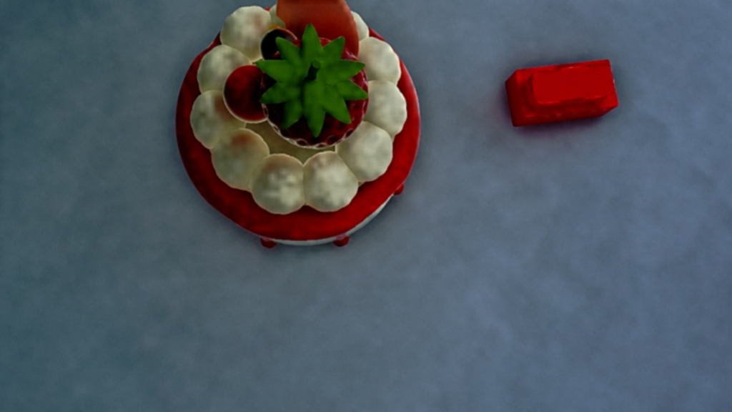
Prompt: How distant is the red toy brick near column 554, row 99 from the strawberry cake near column 313, row 109? No need to be exact. Say it as you would aloud.
Response: nine centimetres

Prompt: I'd like to know which is nearer the camera: the spot at pixel column 429, row 184 or the strawberry cake near column 313, row 109.
Response: the strawberry cake near column 313, row 109

Prompt: Tell me the distance between the camera and the spot at pixel column 78, row 274. No need to be exact. Say it as you would aloud.
Response: sixteen centimetres

Prompt: Camera distance of the spot at pixel column 434, row 357? No need to be exact. Say it as you would aloud.
Response: sixteen centimetres

Prompt: how far away is the red toy brick near column 554, row 99 from the camera in this shot
No need to be exact. Say it as you would aloud.
Response: sixteen centimetres

